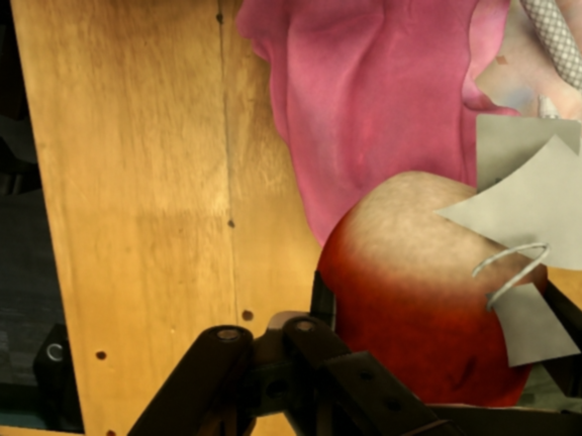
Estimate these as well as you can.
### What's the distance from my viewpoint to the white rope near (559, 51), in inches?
8.8in

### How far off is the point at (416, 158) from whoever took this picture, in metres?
0.216m

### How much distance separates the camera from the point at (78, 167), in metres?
0.352m

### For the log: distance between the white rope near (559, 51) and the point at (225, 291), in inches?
10.9in

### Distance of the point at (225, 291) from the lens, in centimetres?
36.6cm

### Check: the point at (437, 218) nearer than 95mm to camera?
no

